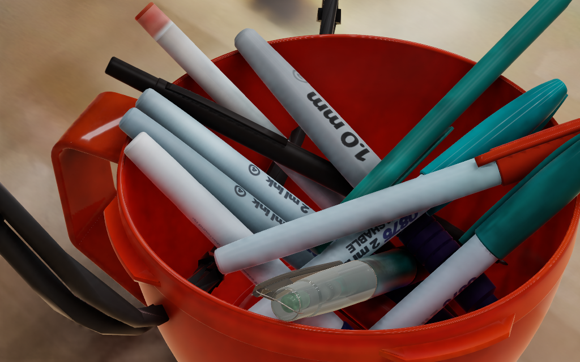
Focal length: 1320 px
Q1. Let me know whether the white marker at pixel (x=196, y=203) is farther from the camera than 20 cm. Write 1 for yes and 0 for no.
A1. 1

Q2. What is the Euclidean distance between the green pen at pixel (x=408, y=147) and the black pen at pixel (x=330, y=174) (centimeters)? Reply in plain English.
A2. As the crow flies, the green pen at pixel (x=408, y=147) to the black pen at pixel (x=330, y=174) is 2.9 cm.

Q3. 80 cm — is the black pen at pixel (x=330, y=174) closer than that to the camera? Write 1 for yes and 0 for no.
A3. 1

